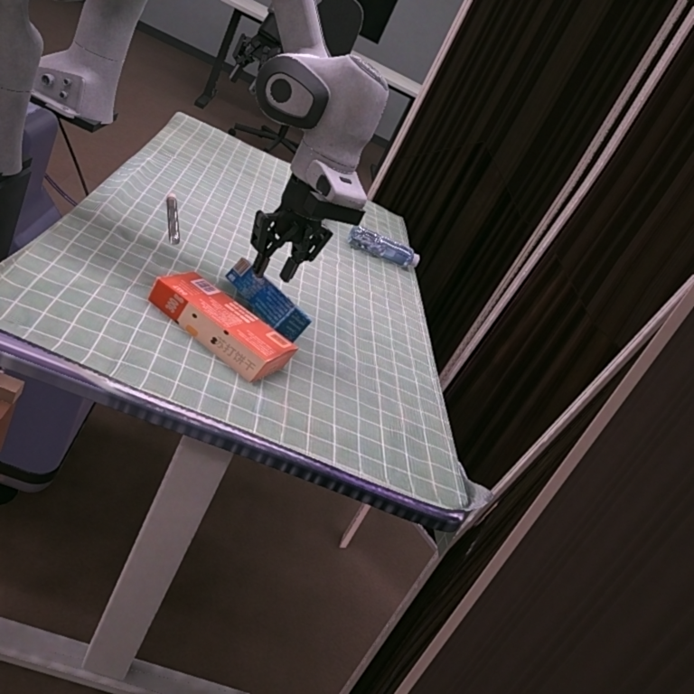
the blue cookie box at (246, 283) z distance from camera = 1.25 m.
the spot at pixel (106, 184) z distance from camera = 1.46 m.
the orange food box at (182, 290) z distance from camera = 1.13 m.
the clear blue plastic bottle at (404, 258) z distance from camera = 1.81 m.
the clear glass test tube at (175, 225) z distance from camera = 1.39 m.
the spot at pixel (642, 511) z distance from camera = 0.37 m.
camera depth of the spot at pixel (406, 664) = 0.92 m.
